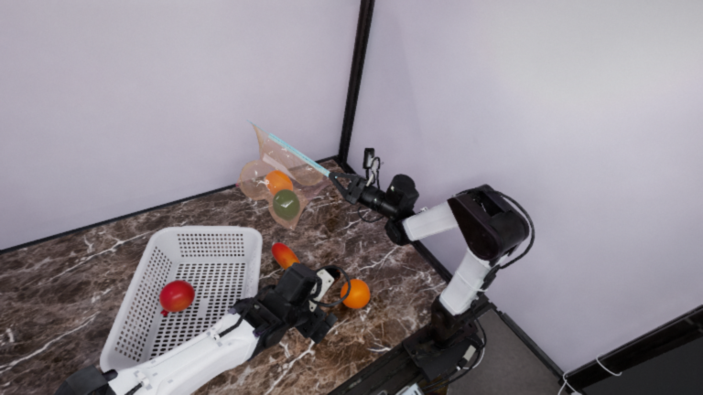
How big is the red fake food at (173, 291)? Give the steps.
Real size ~ 7.2 cm
Opposite edges: (170, 281), (180, 310)
Apparent size = sqrt((180 - 170)**2 + (310 - 281)**2) = 31 px
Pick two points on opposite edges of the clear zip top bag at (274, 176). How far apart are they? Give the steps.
Real size ~ 16.9 cm
Opposite edges: (259, 200), (294, 148)
Apparent size = sqrt((294 - 259)**2 + (200 - 148)**2) = 63 px
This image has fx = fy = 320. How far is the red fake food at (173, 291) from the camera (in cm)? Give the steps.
Distance from the camera = focal length * real size / apparent size = 320 * 7.2 / 31 = 74.3 cm
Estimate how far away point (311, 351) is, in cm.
74.5
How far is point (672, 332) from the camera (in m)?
0.547
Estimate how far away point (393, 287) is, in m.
0.899
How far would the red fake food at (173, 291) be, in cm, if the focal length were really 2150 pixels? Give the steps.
Distance from the camera = focal length * real size / apparent size = 2150 * 7.2 / 31 = 499.4 cm
